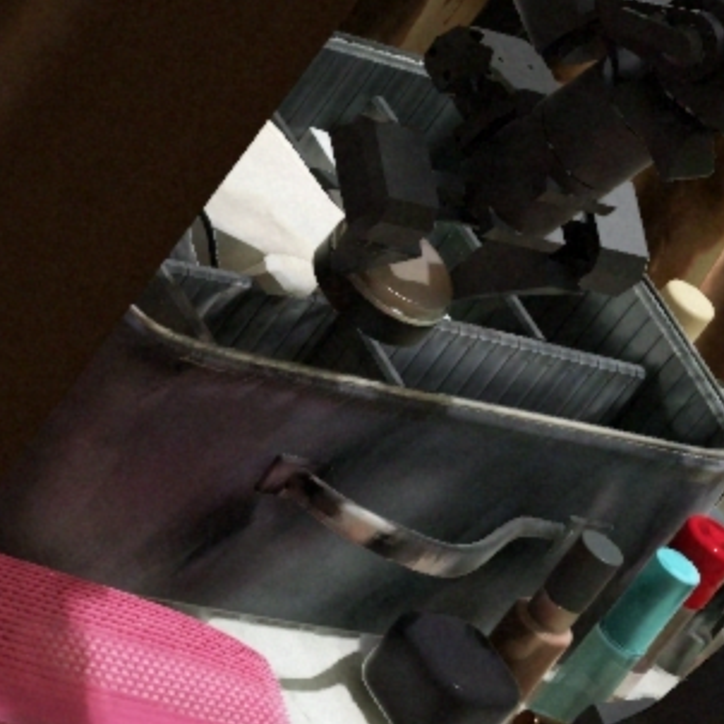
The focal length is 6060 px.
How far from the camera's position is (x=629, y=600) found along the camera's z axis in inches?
127.06

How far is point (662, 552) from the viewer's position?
10.581ft

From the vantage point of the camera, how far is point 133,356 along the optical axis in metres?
3.00

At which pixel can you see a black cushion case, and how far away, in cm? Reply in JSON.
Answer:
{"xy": [423, 662], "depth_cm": 316.0}

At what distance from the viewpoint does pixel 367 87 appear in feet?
11.27

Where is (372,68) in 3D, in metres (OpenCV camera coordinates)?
(0.006, -0.166, 3.426)

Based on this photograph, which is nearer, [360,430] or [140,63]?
[140,63]

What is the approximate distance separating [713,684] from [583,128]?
0.28 metres

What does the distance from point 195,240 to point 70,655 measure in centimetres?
29.3

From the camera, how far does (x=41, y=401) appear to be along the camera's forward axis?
61.38 inches

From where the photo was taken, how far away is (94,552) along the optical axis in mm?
3073

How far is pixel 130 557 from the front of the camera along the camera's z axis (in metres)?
3.09

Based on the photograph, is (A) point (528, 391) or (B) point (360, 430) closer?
(B) point (360, 430)

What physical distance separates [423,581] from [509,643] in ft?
0.19

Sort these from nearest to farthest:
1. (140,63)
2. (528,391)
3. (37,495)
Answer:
1. (140,63)
2. (37,495)
3. (528,391)

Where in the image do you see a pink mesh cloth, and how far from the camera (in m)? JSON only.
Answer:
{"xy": [51, 650], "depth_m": 3.000}

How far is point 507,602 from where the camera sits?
326.4 centimetres

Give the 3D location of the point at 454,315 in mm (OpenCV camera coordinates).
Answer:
(51, -26, 3356)

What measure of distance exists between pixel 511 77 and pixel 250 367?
7.69 inches
